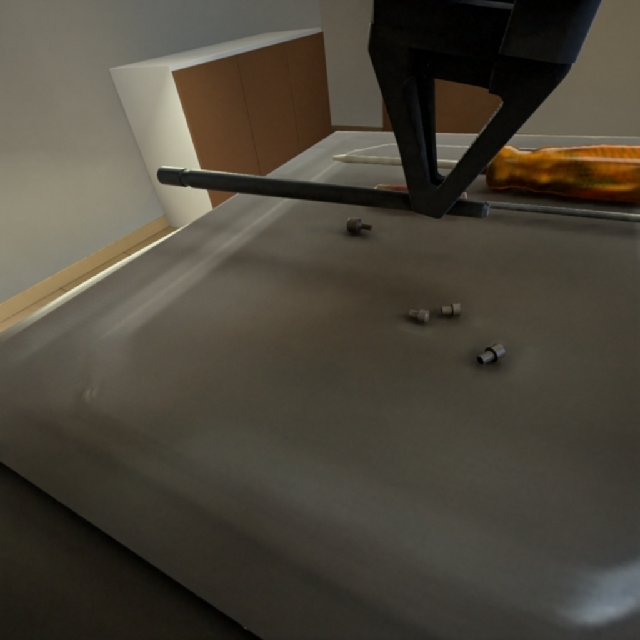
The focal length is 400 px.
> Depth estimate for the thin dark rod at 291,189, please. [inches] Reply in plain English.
Looking through the camera, the thin dark rod at 291,189 is about 8.7 inches away.
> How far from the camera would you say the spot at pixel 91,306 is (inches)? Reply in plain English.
The image puts the spot at pixel 91,306 at a depth of 8.6 inches.
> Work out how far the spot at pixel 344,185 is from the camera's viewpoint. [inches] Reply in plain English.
The estimated depth of the spot at pixel 344,185 from the camera is 8.3 inches.
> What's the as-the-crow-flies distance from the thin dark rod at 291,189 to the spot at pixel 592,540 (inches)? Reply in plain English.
A string stretched from the thin dark rod at 291,189 to the spot at pixel 592,540 would measure 7.7 inches.
